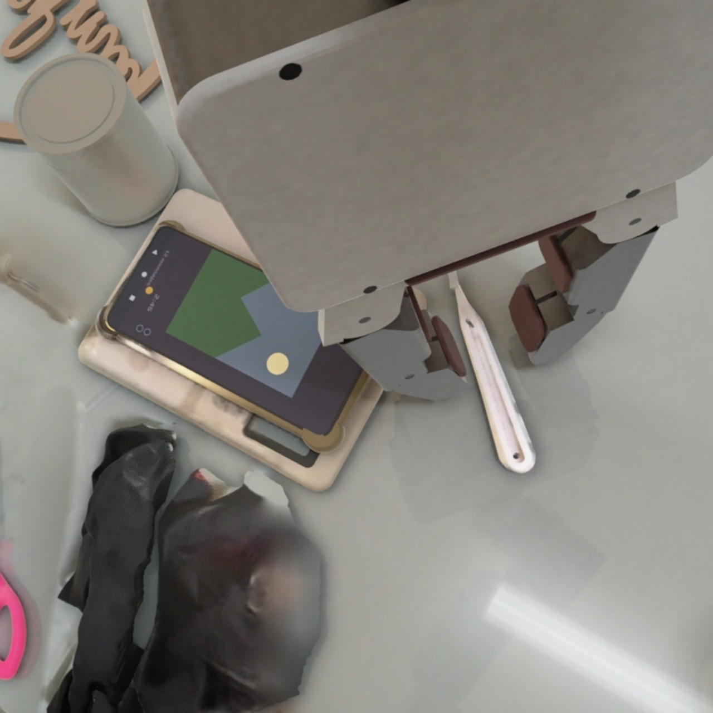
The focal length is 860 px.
### Which has the larger distance to the camera, the black cloth located at (234, 541) or the wooden sign located at (138, 81)? Tell me briefly.
Probably the wooden sign.

### How far away from the viewer does the white utensil located at (500, 417) sit, in cm? Answer in a sentence.
The depth is 45 centimetres.

### Find the depth of the point at (596, 136). (Unit: cm) Answer in a sentence.
I'd say 25 centimetres.

### So how far away from us is the scissors located at (18, 645) in this picture, in cm? Tell me briefly.
Roughly 45 centimetres.

### nearer the camera? the point at (605, 249) or the point at (123, 589)
Answer in a sentence.
That would be the point at (605, 249).

### Does the camera see the point at (349, 271) at a greater distance than the point at (275, 512)?
no

### Tell me the distance from the viewpoint to the point at (406, 357). (Unit: cm) Answer in a sentence.
The depth is 38 centimetres.

### Let me know the depth of the point at (577, 336). (Unit: cm) Tell me briefly.
Somewhere near 43 centimetres.

